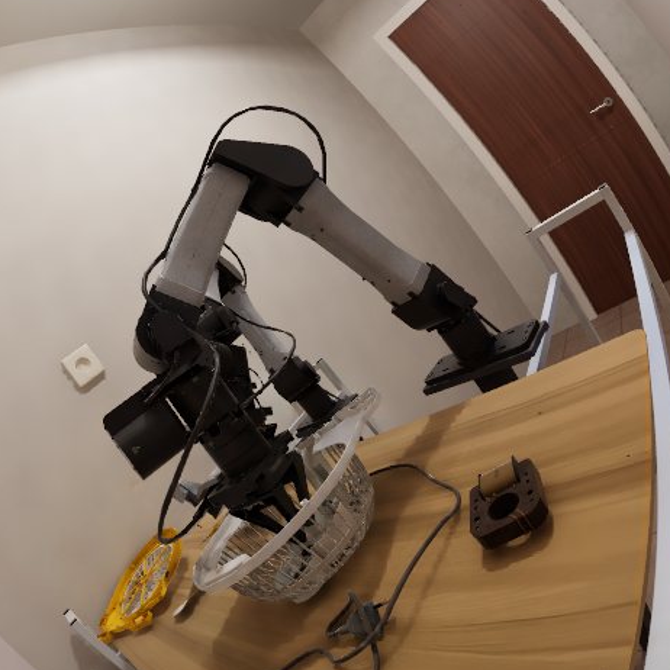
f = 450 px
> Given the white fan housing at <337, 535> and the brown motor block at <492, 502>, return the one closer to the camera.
The brown motor block.
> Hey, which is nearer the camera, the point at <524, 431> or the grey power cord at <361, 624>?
The grey power cord at <361, 624>.
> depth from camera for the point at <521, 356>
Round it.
56 cm.
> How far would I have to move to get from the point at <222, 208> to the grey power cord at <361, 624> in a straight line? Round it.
44 cm.
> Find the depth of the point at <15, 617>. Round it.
63 cm.
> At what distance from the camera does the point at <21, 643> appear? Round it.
61 cm.
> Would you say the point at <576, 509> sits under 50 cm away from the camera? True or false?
True.
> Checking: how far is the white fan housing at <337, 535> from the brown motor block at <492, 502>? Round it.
19 cm.
